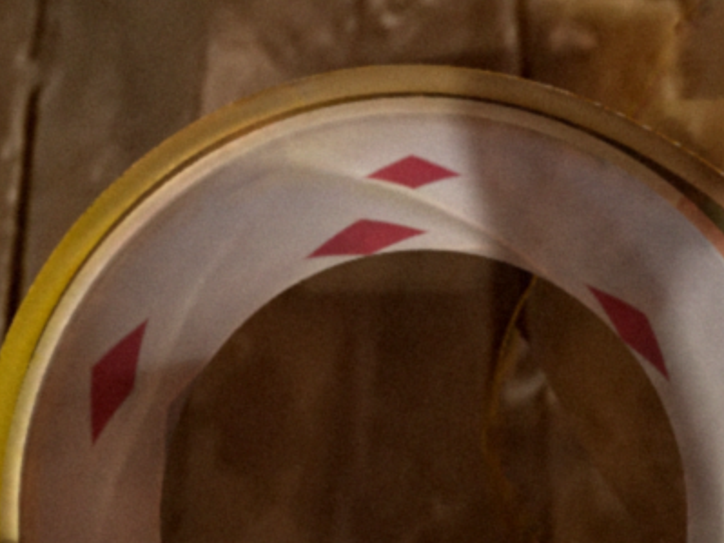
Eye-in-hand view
how far away is pixel (712, 46) from the camera in this shot
Answer in cm. 20.2
how far away is pixel (539, 189) from the camera in this shot
Answer in cm. 11.6
how far away is pixel (191, 149) from the camera in this shot
Answer in cm. 10.5
how far away is pixel (367, 471) from the camera in this shot
Answer in cm. 18.2
how far away is pixel (39, 445) from the camera in this shot
Answer in cm. 9.9
how far away is pixel (710, 247) from the camera in this shot
Answer in cm. 9.7
What's the z-distance of pixel (71, 534) from the camera, in cm? 10.7
